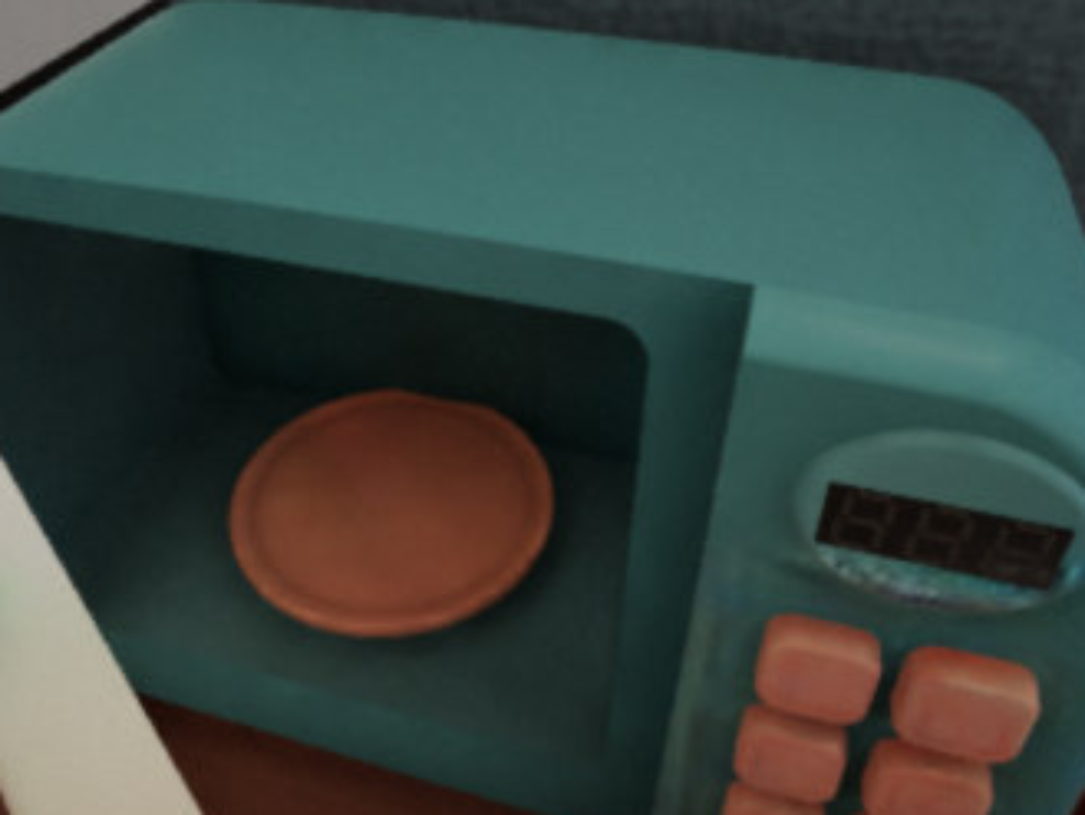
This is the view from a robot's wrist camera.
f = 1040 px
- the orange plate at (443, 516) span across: 80 mm
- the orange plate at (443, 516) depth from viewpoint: 259 mm
